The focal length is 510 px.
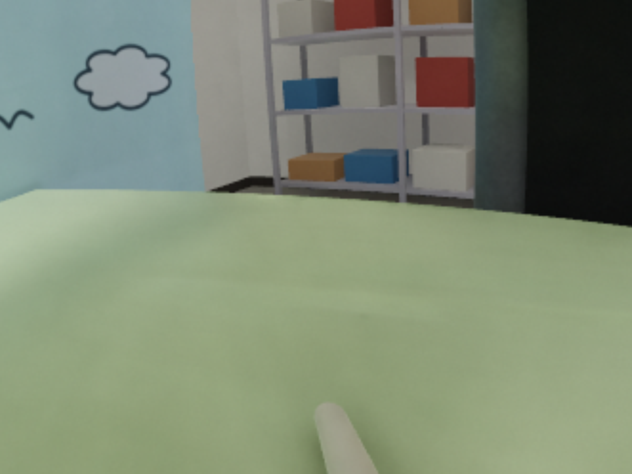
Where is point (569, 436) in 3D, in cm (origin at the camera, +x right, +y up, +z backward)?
(5.2, -4.0, -9.0)

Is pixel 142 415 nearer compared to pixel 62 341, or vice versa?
pixel 142 415

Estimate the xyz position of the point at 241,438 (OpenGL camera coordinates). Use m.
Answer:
(-0.016, -0.042, -0.101)

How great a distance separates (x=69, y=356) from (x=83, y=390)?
23 millimetres

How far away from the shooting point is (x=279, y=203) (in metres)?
0.299

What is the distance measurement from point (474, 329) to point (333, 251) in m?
0.084

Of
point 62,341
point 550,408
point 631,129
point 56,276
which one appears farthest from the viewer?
point 631,129

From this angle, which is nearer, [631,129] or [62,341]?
[62,341]

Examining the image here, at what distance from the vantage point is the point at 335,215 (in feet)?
0.868

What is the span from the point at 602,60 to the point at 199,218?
0.278 metres

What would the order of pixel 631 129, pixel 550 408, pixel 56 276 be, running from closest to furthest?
pixel 550 408, pixel 56 276, pixel 631 129

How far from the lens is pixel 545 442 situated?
0.293 ft

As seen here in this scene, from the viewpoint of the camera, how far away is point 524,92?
325mm

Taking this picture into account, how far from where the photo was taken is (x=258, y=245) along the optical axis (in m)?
0.226

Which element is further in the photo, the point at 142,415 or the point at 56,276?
the point at 56,276

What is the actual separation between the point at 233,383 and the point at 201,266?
0.091 meters

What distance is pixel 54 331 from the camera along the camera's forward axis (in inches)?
6.20

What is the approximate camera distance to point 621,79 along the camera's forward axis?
0.950 feet

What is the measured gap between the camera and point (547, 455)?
8.6 centimetres

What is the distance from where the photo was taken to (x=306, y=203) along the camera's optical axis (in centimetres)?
29.3

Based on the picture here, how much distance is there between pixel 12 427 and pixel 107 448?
0.032m

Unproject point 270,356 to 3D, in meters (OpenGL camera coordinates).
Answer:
(-0.012, -0.032, -0.133)

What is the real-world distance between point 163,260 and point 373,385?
0.131 metres
